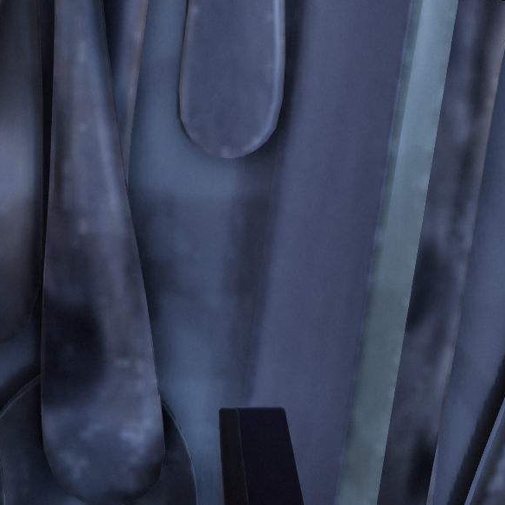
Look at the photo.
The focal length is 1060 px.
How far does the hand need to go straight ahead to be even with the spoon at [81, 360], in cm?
5 centimeters
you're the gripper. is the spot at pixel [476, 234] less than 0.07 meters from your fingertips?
No
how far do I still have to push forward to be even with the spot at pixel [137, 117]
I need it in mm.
57 millimeters
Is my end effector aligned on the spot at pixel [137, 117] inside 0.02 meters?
No
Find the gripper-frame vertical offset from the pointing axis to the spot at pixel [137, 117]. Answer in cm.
Up by 3 centimeters
